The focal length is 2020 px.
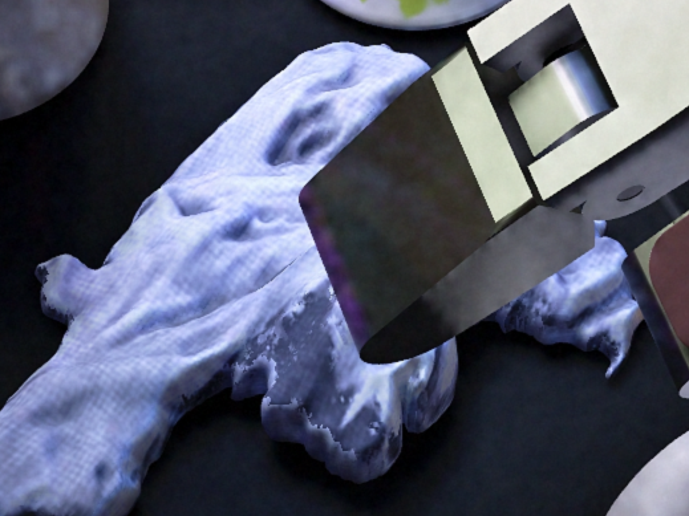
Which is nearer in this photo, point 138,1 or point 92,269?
point 92,269

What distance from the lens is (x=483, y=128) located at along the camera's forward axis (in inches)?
13.31

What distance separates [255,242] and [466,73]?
0.249m

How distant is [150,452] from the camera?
573mm

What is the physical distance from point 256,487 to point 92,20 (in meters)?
0.160

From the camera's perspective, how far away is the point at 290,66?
2.032 ft

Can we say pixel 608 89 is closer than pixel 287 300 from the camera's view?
Yes

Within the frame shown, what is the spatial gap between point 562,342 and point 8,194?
0.576 feet

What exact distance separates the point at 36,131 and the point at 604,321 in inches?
7.39

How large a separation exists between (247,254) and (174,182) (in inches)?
1.45

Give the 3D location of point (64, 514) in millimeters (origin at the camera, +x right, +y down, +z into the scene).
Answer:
(-78, 71, 559)

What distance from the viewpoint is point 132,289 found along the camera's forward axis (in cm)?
58.5

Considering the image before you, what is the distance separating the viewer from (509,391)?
0.585m

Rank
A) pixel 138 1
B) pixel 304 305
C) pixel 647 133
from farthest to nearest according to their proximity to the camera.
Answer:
pixel 138 1
pixel 304 305
pixel 647 133

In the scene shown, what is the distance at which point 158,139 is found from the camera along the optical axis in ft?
2.064

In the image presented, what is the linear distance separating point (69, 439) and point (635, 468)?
16.0 cm

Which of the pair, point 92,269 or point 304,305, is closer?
point 304,305

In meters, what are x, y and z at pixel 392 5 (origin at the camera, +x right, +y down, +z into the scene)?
(0.015, -0.079, 0.638)

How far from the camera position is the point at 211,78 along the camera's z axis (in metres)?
0.639

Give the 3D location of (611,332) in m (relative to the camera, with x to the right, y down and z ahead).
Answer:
(0.077, 0.021, 0.581)

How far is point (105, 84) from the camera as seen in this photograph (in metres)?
0.639

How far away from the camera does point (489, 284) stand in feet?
1.160

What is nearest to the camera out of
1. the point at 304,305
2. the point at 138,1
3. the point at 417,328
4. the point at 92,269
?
the point at 417,328
